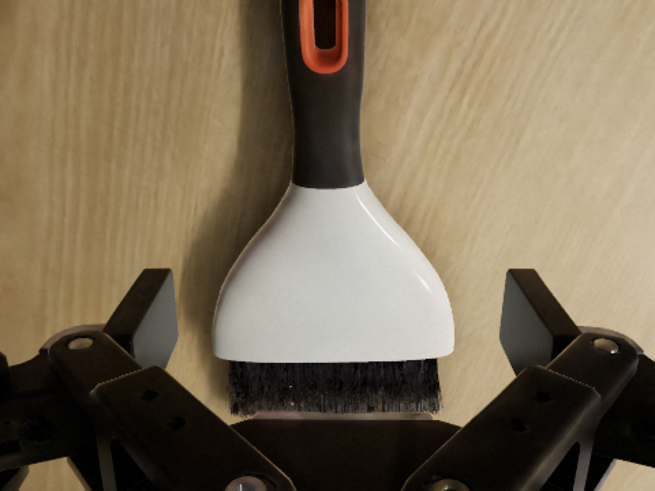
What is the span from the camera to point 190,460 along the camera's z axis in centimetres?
8.5

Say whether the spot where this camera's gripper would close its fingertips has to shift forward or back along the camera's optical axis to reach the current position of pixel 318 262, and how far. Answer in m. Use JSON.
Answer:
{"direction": "forward", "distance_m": 0.154}

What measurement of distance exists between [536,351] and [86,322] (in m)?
0.331

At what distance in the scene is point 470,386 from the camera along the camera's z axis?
43.0cm

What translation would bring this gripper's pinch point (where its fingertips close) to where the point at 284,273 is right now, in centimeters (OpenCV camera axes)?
(-2.6, 0.5, 15.9)

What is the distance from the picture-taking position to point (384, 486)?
0.089 m

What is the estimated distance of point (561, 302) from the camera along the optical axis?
387 mm

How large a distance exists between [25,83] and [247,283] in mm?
149

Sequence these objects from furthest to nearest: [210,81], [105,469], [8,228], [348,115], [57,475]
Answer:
1. [57,475]
2. [8,228]
3. [210,81]
4. [348,115]
5. [105,469]

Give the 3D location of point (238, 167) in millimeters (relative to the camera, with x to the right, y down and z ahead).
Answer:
(-48, -42, 339)

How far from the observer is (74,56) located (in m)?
0.306

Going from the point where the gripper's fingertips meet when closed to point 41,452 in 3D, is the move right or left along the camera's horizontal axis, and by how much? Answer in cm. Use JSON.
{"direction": "left", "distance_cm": 5.7}

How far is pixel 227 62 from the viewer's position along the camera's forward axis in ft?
1.006

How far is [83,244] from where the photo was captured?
36.9 centimetres

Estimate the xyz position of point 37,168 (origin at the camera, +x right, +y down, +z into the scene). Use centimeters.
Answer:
(-15.5, -4.1, 34.1)

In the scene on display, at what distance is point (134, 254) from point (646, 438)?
0.307m

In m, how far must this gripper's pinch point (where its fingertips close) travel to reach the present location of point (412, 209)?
0.181

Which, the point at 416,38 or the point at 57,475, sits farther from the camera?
the point at 57,475

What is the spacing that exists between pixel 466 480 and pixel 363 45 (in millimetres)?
233

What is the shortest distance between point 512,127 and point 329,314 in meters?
0.140

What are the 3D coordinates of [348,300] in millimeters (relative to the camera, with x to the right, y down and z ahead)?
(12, 30, 350)

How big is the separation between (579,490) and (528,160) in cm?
25.1

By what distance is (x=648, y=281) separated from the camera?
1.239 feet

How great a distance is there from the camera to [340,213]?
31.4cm

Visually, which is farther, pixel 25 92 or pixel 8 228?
pixel 8 228

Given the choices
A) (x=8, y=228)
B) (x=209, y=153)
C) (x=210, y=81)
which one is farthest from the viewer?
(x=8, y=228)

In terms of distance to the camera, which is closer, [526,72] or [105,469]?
[105,469]
